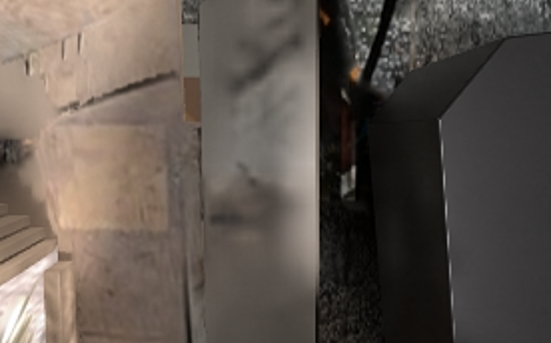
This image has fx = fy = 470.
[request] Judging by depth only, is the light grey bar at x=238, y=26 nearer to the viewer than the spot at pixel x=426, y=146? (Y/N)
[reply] Y
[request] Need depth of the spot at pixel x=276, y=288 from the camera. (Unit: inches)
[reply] 5.6
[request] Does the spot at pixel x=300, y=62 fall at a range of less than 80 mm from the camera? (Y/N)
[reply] N
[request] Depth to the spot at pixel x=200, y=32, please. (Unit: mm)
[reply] 135
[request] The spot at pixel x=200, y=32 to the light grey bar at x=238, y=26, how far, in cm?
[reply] 1.1
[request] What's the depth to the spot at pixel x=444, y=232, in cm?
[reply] 42.3
